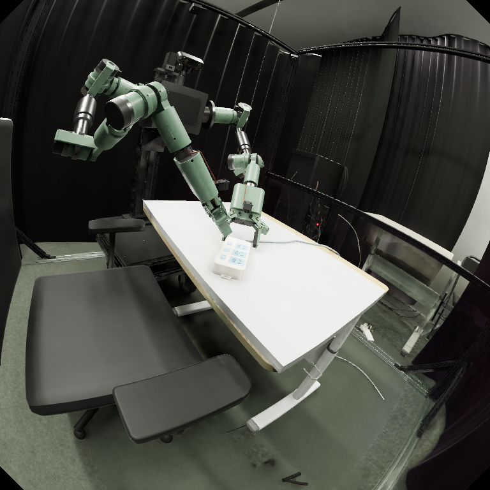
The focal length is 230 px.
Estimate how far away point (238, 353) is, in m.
1.050
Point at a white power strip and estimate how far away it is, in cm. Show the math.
Position in the image: (234, 258)
Opposite edges: (216, 255), (246, 263)
Apparent size = sqrt((246 - 216)^2 + (263 - 255)^2) = 31 px
Physical size: about 6.9 cm
Distance = focal length * physical size / apparent size = 230 * 6.9 / 31 = 51.2 cm
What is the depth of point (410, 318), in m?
1.660
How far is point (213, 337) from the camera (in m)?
1.115
